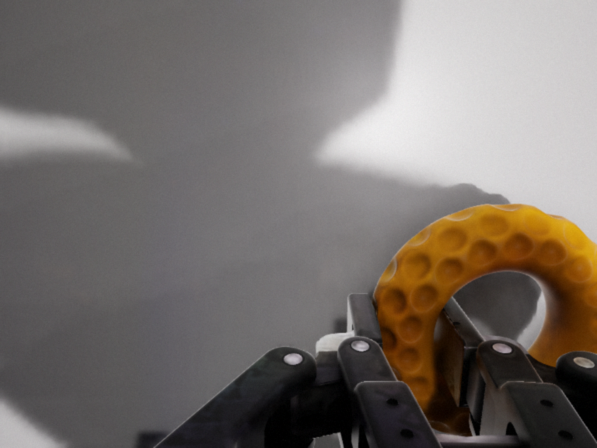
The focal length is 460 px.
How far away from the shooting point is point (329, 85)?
0.560 feet

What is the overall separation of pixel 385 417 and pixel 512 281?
132mm

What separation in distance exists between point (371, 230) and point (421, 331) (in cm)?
5.0

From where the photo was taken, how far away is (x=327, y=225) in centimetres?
18.5

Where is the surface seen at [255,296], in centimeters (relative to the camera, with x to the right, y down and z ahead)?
(-1.8, 3.0, 19.2)

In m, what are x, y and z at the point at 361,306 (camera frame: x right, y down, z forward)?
(0.021, 0.027, 0.154)

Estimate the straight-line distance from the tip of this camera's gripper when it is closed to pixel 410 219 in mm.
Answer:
41

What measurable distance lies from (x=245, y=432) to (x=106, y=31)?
14.0cm

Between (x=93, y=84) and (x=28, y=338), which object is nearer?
(x=93, y=84)

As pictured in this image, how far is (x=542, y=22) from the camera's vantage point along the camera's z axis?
6.65 inches

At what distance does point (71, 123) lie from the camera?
6.66 inches

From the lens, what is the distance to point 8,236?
0.179 m

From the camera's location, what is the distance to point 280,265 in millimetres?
189

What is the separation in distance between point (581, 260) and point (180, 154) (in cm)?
14.3

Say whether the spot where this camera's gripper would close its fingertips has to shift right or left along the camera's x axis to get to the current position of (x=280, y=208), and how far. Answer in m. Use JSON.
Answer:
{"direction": "left", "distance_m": 0.043}

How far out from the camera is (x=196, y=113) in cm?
17.1

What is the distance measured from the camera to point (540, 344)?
6.63 inches

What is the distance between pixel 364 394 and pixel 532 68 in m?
0.142

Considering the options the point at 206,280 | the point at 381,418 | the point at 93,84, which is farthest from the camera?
the point at 206,280

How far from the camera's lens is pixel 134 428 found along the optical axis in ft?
0.677

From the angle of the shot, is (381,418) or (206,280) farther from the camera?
(206,280)

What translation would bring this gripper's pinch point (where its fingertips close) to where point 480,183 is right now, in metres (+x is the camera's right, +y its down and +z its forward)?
(0.037, -0.050, 0.015)

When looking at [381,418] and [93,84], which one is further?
[93,84]

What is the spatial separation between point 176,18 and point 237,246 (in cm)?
8.7

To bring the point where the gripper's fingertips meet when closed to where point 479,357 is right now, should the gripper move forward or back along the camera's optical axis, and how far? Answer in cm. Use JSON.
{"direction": "back", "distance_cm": 4.7}

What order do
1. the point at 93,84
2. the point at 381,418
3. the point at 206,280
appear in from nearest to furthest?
the point at 381,418, the point at 93,84, the point at 206,280

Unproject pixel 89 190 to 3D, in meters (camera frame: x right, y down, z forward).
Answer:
(-0.080, -0.013, 0.176)
